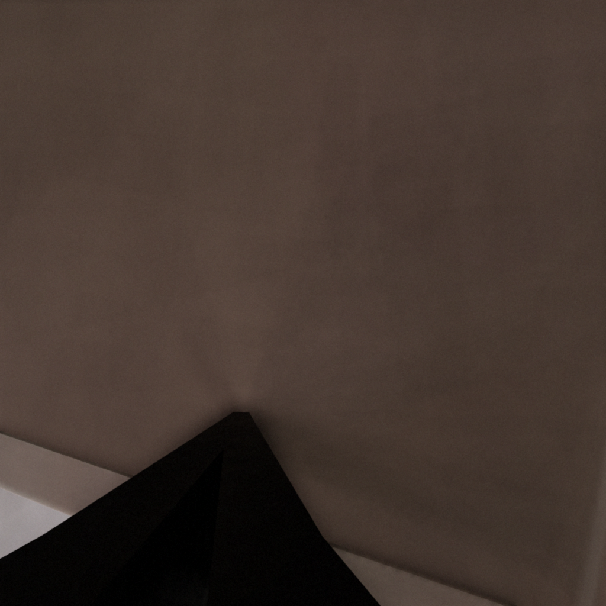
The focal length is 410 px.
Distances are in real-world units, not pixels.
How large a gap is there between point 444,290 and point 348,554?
0.157 feet

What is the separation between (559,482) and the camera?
0.061 meters

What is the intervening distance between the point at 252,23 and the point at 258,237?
0.040m

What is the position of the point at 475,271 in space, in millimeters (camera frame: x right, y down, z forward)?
(27, -5, 64)

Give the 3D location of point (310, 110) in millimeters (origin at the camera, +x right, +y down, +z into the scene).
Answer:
(1, -34, 73)

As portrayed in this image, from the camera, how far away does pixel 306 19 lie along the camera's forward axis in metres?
0.073

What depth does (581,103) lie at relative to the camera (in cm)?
6.0

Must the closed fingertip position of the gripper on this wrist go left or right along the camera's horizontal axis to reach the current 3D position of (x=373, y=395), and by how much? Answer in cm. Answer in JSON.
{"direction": "right", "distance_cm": 2.3}

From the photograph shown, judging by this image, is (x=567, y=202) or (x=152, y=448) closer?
(x=567, y=202)

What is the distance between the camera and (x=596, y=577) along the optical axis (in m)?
0.060

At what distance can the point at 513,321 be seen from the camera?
0.063 m

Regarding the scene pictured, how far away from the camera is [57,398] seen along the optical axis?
0.090 m

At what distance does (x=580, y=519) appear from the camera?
6.0 centimetres

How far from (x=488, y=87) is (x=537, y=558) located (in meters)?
0.073

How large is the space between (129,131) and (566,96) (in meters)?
0.079

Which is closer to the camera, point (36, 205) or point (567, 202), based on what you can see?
point (567, 202)

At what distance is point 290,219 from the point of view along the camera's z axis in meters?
0.074

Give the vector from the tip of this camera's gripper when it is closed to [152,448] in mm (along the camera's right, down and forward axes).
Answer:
(-20, 4, 8)

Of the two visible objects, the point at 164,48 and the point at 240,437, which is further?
the point at 164,48

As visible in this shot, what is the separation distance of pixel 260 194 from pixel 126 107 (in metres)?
0.036

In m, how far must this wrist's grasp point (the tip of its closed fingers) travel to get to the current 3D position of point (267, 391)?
0.011

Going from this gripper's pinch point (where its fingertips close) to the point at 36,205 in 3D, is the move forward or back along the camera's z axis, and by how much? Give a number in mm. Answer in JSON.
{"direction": "forward", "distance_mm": 18}

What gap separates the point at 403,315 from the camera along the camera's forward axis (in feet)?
0.222

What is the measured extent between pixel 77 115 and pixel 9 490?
0.285ft

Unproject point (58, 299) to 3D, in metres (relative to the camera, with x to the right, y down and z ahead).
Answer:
(-0.054, -0.001, 0.090)
